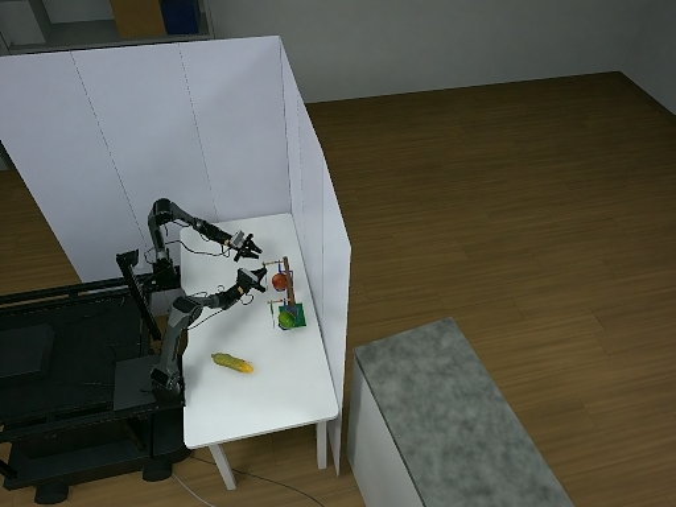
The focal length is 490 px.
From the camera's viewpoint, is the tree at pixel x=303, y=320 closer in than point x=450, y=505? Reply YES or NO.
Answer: NO
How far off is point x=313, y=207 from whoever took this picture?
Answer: It's roughly 1.86 m from the lens.
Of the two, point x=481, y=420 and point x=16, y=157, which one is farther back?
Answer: point x=16, y=157
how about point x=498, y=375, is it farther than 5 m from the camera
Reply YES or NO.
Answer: NO
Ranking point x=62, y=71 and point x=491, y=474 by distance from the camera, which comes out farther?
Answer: I'd go with point x=62, y=71.
